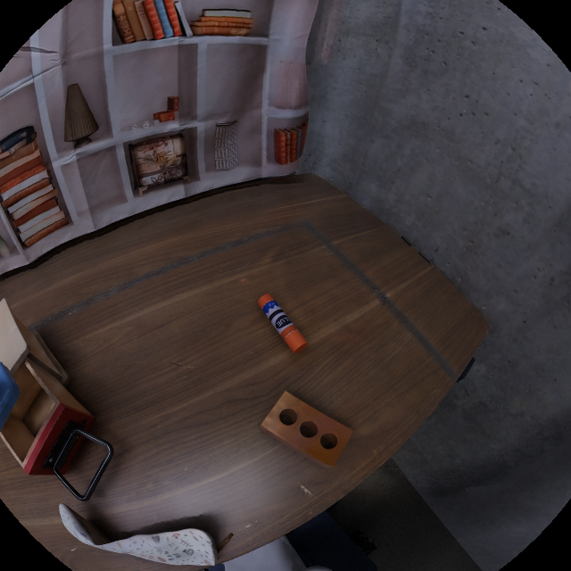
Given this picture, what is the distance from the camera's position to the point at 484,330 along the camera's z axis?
1.405 feet

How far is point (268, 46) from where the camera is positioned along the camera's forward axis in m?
0.386

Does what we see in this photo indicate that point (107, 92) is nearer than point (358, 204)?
Yes

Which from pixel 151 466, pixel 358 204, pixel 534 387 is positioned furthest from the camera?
pixel 358 204

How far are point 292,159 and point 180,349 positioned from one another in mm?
561

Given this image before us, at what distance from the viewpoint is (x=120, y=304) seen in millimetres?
370

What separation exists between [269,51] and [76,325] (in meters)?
0.723

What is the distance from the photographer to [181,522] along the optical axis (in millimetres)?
178

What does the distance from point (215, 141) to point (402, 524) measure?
66.94 inches

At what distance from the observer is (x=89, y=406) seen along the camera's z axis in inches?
9.75

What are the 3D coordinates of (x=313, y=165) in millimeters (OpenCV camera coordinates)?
(101, -431, 806)

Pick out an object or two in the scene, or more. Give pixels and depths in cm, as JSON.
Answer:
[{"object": "orange glue stick", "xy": [279, 325], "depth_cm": 36.3}, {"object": "brown block", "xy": [336, 438], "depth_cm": 24.8}, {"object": "red fronted drawer", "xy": [38, 414], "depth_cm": 19.9}, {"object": "white speckled case", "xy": [186, 542], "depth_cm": 13.8}]

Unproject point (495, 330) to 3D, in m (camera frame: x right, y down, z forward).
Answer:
(0.503, 0.108, 0.429)

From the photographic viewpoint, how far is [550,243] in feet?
0.886

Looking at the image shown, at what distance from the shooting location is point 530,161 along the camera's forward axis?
25.2cm

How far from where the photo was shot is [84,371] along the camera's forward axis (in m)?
0.279

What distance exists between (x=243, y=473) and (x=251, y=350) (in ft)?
0.586
